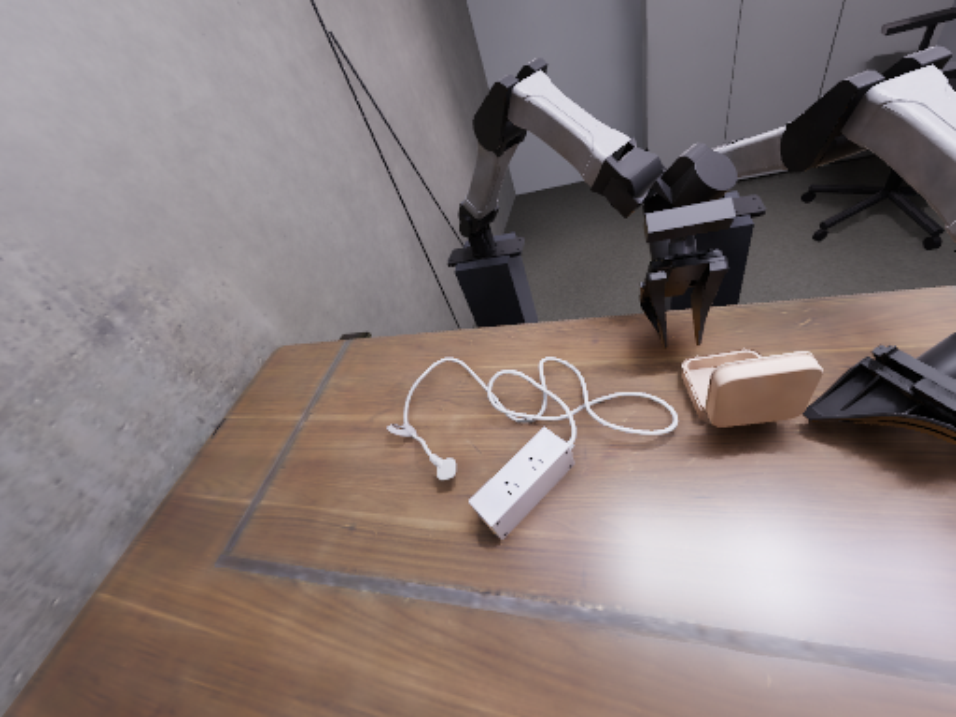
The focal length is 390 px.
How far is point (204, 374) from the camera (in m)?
0.821
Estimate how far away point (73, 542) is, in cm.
62.0
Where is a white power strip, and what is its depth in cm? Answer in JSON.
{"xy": [499, 501], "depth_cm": 47.1}
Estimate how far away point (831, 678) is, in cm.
32.8
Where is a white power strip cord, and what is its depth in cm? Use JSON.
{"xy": [445, 471], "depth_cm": 54.4}
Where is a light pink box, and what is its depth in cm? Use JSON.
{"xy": [734, 393], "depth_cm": 42.2}
